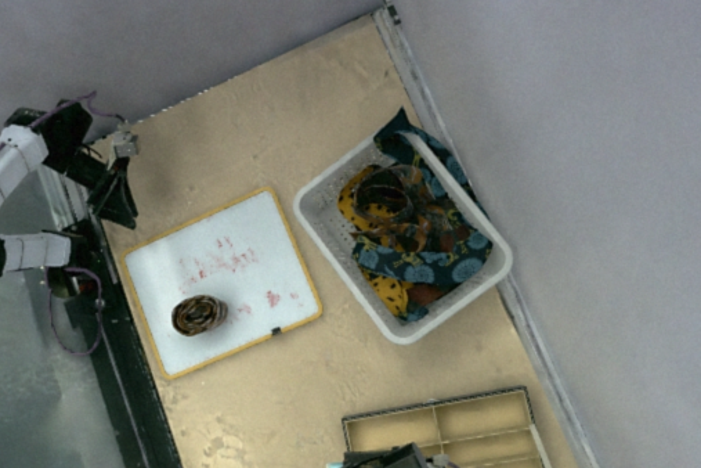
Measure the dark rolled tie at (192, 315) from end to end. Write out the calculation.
True size ≈ 11.5 cm
Edge pixels: (171, 323), (227, 304)
Apparent size = √((227 - 171)² + (323 - 304)²) = 59 px
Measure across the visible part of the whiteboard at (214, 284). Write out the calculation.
True size ≈ 35.7 cm
Edge pixels: (141, 315), (298, 249)
Apparent size = √((298 - 141)² + (315 - 249)²) = 170 px
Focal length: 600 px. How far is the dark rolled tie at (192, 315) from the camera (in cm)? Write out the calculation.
Distance from the camera = focal length · true size / apparent size = 600 · 11.5 / 59 = 116.9 cm
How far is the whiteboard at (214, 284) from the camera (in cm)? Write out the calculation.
Distance from the camera = focal length · true size / apparent size = 600 · 35.7 / 170 = 126.0 cm
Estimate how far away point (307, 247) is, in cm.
122.1
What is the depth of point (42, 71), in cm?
106.1
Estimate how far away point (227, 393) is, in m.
1.22
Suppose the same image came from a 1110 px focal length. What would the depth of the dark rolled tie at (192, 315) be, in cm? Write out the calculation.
Distance from the camera = focal length · true size / apparent size = 1110 · 11.5 / 59 = 216.4 cm
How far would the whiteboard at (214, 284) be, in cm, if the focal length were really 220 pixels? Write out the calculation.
Distance from the camera = focal length · true size / apparent size = 220 · 35.7 / 170 = 46.2 cm
